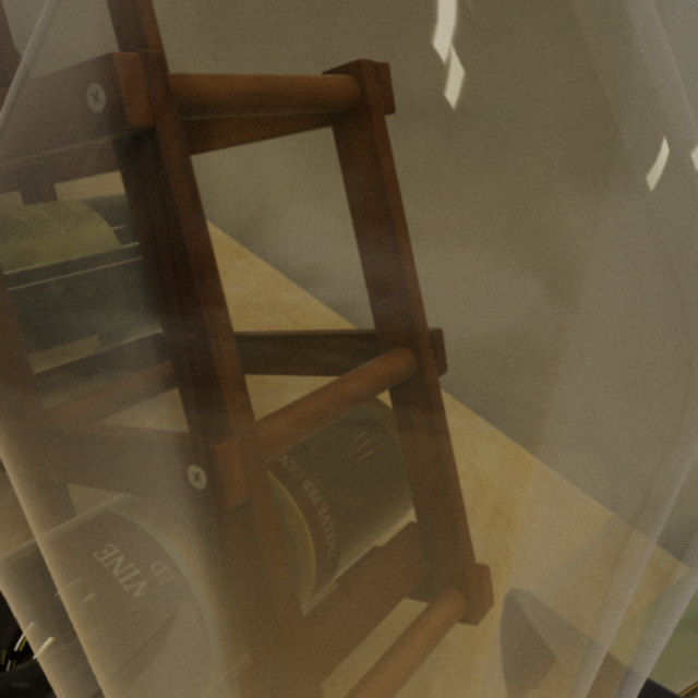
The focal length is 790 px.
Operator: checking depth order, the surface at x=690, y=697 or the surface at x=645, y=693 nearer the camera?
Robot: the surface at x=645, y=693
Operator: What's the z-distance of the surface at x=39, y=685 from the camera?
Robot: 88 millimetres
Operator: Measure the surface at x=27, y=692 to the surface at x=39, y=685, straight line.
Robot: 2 millimetres
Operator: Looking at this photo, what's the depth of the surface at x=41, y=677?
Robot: 91 millimetres
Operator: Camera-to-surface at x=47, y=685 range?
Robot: 88 millimetres
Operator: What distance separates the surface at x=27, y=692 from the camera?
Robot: 86 millimetres
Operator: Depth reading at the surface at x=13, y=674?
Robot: 91 millimetres
